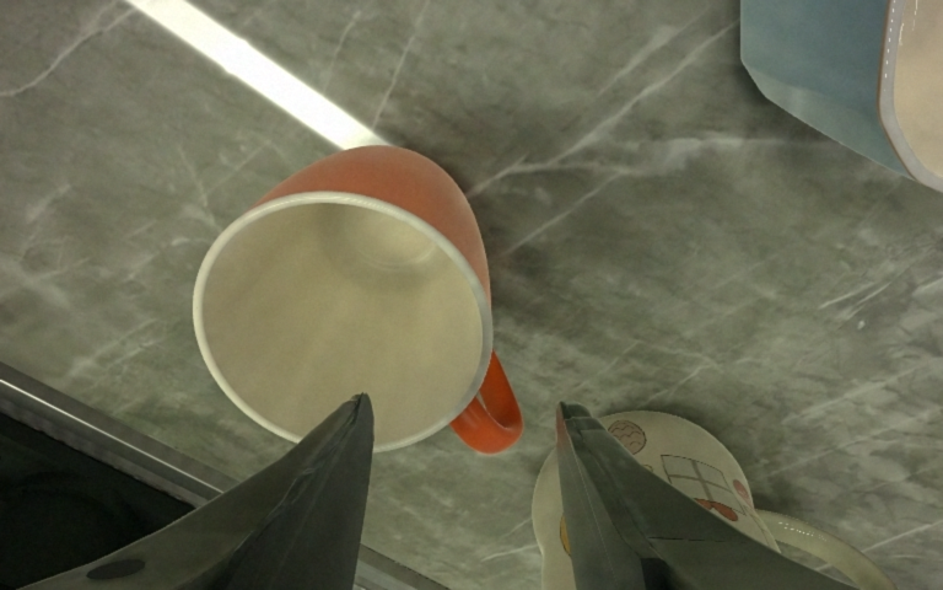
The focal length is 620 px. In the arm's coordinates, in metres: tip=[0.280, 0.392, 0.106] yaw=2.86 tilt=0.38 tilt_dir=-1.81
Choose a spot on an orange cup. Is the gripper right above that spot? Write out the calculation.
Orange cup: at (322, 300)
Going straight down, the gripper lands at: (469, 232)
Error right in the image ≈ -0.058 m
Error up in the image ≈ -0.028 m
Image right, in the arm's axes = (cos(yaw), sin(yaw)) = (cos(2.86), sin(2.86)) = (-0.961, 0.278)
Image up, in the arm's axes = (-sin(yaw), cos(yaw)) = (-0.278, -0.961)
Move = error right × image right + error up × image up = -0.058 × (-0.961, 0.278) + (-0.028) × (-0.278, -0.961) = (0.064, 0.011) m
Goal = tip + move = (0.280, 0.392) + (0.064, 0.011) = (0.344, 0.403) m
Length of the move = √(0.064² + 0.011²) = 0.065 m
Lined up (within 0.02 m)? 0.065 ≥ 0.02, so no
